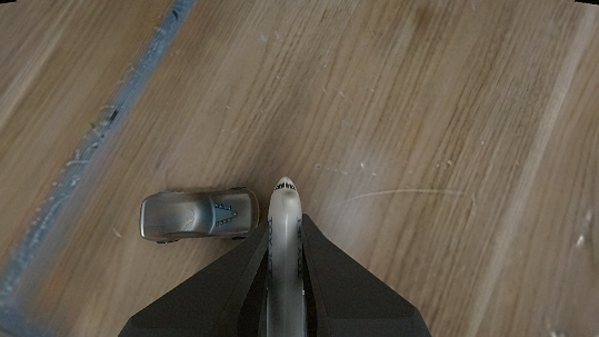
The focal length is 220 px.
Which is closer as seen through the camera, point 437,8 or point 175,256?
point 175,256

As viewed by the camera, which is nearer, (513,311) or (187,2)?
(513,311)

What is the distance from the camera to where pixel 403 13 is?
0.681ft

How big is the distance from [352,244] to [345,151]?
7.7cm

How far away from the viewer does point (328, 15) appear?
0.208 metres

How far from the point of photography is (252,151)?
195 mm

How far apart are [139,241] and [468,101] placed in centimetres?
30.7

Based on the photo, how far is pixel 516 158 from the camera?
0.192 metres

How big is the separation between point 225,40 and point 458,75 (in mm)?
216

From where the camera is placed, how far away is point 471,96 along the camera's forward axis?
0.198 meters

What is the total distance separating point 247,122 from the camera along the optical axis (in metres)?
0.198

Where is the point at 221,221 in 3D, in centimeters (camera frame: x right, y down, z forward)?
(-5.9, 4.0, 17.1)

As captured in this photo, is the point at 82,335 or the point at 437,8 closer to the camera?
the point at 82,335

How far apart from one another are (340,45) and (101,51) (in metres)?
0.227

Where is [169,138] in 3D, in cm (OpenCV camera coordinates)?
(-11.6, -2.8, 19.7)

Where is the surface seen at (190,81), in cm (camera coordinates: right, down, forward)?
(-10.1, -8.1, 20.3)

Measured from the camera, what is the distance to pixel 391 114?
0.197 m

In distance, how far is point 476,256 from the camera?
18.4cm

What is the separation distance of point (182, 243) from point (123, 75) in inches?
6.48

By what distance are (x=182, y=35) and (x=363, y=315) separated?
258 mm

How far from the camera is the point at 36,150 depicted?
0.197 m
